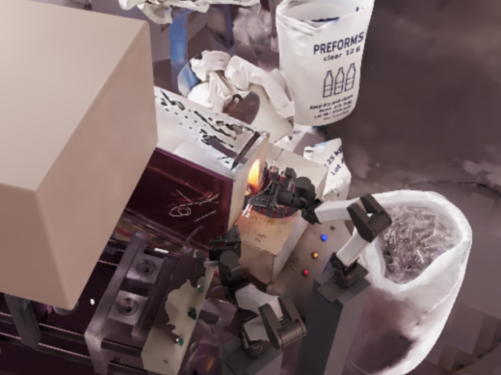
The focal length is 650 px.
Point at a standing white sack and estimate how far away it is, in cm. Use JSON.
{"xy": [326, 68], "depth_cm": 357.1}
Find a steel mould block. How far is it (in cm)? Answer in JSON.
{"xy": [124, 307], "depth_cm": 210.0}
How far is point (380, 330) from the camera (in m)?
2.590
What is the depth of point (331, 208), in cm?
207.7
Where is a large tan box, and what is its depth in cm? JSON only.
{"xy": [29, 159], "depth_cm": 139.5}
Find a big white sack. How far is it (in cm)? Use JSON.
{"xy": [407, 321], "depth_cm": 249.9}
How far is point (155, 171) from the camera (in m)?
2.564
